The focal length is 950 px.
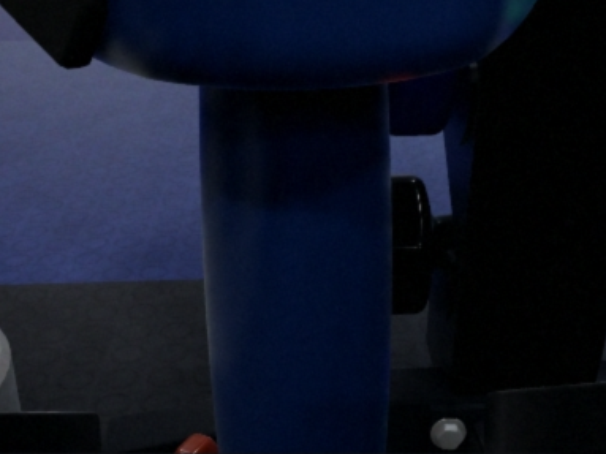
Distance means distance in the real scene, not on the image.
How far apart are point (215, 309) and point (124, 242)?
2.678 ft

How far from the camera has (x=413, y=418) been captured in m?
0.61

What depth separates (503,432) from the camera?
10.8cm

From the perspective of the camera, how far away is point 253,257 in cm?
14.4

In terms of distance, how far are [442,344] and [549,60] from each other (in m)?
0.23

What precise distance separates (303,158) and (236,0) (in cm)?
3.5

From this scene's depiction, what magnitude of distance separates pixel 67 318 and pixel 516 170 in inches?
17.94

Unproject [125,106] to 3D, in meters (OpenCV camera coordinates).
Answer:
(-0.253, -0.172, 1.372)

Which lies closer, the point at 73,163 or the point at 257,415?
the point at 257,415

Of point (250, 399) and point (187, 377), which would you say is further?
point (187, 377)

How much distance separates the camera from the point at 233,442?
0.17 metres

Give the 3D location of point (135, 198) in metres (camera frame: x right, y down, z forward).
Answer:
(-0.185, -0.032, 1.059)

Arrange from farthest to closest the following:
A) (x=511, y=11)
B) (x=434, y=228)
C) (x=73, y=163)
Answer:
(x=73, y=163) → (x=434, y=228) → (x=511, y=11)

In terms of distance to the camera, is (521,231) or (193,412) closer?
(521,231)

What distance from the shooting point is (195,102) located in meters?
1.39

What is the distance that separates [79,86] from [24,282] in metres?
0.66

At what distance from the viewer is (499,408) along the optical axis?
11.2 cm

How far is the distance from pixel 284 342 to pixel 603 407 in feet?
0.27

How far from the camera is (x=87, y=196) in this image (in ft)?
3.50

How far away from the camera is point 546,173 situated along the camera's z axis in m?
0.51

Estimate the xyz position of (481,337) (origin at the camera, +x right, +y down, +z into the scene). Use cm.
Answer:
(10.9, 6.8, 57.8)

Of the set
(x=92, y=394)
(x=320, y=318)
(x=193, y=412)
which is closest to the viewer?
(x=320, y=318)

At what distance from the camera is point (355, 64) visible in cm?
11.1
